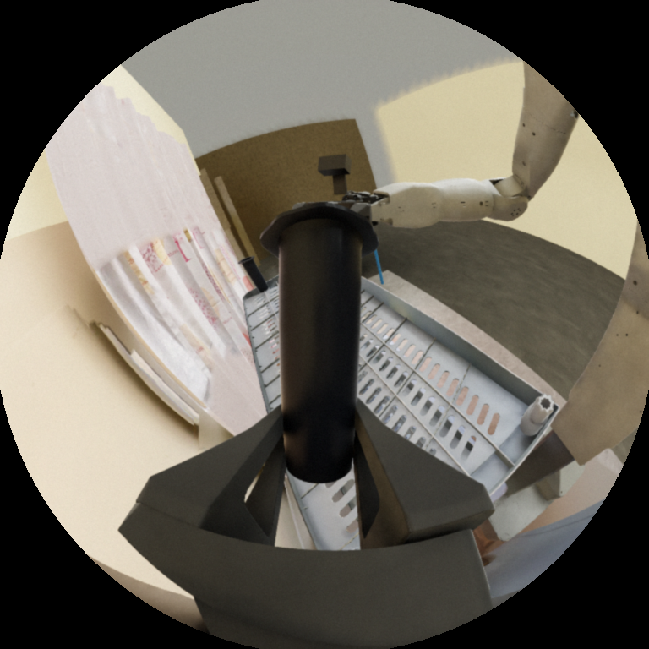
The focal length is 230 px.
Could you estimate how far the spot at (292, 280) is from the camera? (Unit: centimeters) 8.0
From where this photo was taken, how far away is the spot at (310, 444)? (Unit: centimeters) 7.7
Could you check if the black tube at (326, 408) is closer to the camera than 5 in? yes
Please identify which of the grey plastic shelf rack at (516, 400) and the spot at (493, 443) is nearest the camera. spot at (493, 443)
